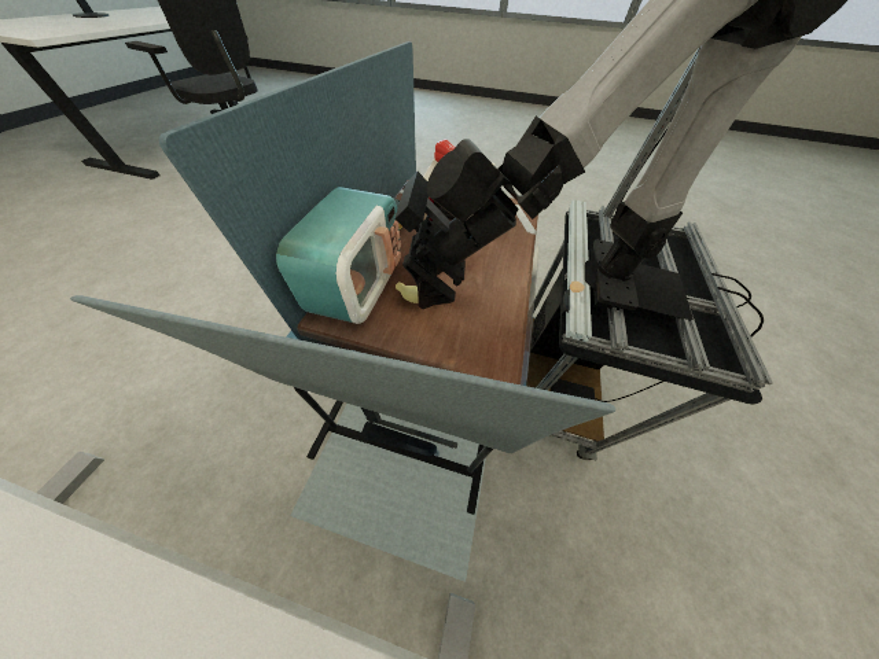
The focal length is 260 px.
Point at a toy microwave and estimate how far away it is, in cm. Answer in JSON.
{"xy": [353, 231], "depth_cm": 38.4}
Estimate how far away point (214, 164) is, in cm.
27.9
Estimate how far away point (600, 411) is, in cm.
25.6
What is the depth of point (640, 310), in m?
0.56
